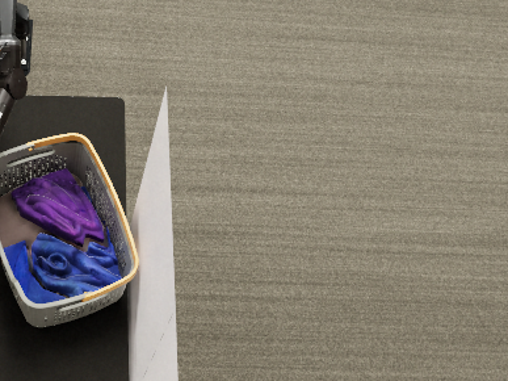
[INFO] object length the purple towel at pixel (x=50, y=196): 0.20 m
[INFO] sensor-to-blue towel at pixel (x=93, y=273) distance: 2.01 m
